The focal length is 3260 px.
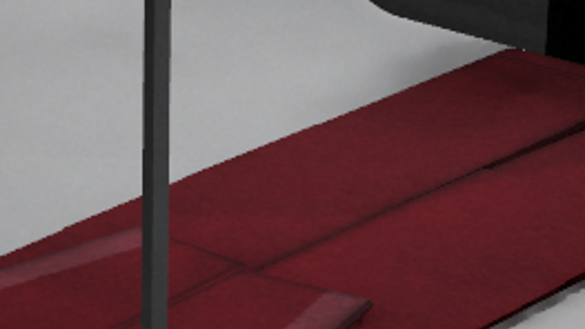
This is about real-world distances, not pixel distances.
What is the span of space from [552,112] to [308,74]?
0.387 feet

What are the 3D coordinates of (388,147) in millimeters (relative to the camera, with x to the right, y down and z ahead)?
(37, -6, 1246)

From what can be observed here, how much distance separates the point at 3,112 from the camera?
1.30m

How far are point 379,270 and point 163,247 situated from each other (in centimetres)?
38.7

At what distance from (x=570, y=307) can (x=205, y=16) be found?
0.35m

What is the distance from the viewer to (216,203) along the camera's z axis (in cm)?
118.3

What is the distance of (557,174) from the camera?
1223mm

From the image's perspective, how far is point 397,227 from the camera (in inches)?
45.68

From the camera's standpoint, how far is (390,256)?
1135 millimetres

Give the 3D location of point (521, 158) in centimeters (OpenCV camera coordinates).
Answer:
(8.7, -0.2, 123.7)

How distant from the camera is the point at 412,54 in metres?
1.39

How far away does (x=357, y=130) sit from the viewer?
1265 mm

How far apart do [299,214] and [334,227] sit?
0.058 feet

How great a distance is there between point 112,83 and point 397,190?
0.593ft

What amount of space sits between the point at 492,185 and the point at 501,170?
2.1 centimetres

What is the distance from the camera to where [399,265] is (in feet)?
3.70

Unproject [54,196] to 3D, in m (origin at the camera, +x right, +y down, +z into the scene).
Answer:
(-0.088, 0.012, 1.211)

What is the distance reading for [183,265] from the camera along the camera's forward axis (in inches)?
43.83
